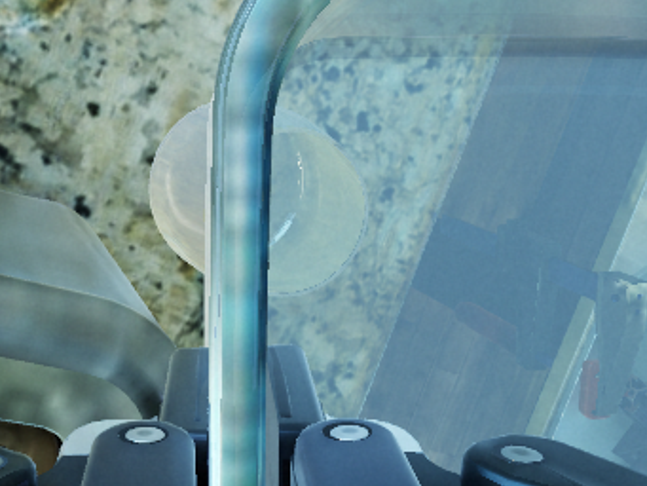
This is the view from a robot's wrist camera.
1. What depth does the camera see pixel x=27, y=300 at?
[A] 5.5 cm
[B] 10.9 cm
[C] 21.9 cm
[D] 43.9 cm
[C]
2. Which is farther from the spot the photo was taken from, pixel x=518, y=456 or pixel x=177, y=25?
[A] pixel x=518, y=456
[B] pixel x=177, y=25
[B]
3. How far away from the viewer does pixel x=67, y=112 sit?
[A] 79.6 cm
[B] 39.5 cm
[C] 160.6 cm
[B]
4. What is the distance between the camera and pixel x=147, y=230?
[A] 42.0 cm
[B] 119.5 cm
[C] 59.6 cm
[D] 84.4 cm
[A]
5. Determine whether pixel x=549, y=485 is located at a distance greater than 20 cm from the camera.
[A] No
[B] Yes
[A]
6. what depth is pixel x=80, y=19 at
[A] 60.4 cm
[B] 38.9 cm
[B]
